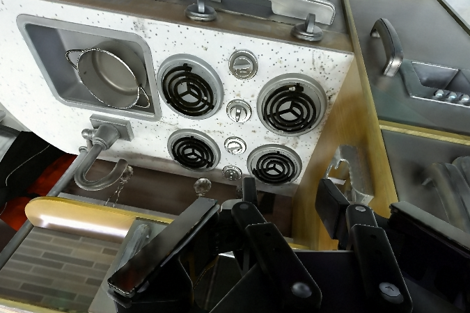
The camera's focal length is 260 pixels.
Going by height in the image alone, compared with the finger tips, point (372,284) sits lower.
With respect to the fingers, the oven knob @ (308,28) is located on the right.
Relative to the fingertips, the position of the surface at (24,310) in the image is lower.
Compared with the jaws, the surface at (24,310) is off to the left.
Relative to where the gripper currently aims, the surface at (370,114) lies 0.131 metres to the right and 0.017 metres up.
